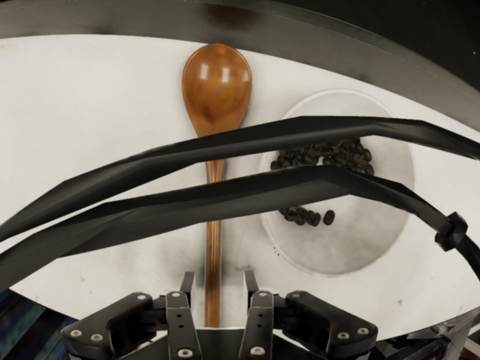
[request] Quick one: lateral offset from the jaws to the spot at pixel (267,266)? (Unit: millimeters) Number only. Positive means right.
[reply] +37
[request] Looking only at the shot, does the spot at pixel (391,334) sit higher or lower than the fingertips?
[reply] lower
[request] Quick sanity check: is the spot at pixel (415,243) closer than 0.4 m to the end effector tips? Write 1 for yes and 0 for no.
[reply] 1
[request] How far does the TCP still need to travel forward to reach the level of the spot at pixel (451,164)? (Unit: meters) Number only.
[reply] 0.011
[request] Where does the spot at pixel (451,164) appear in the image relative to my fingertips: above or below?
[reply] above
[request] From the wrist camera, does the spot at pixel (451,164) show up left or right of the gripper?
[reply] right
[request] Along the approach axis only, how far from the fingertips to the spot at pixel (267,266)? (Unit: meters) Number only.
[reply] 0.010
